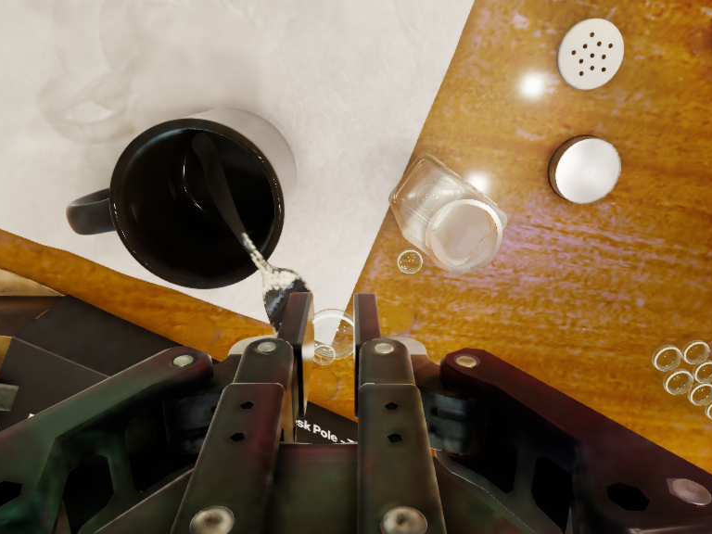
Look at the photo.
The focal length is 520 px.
| range to the fork seen at (276, 284) | 247 mm. |
| range to the clear round disc seen at (339, 331) | 164 mm. |
| range to the surface at (92, 85) | 317 mm. |
| range to the bottle lid seen at (582, 177) | 334 mm. |
| range to the surface at (75, 387) | 313 mm. |
| range to the surface at (145, 483) | 112 mm. |
| range to the surface at (626, 260) | 369 mm. |
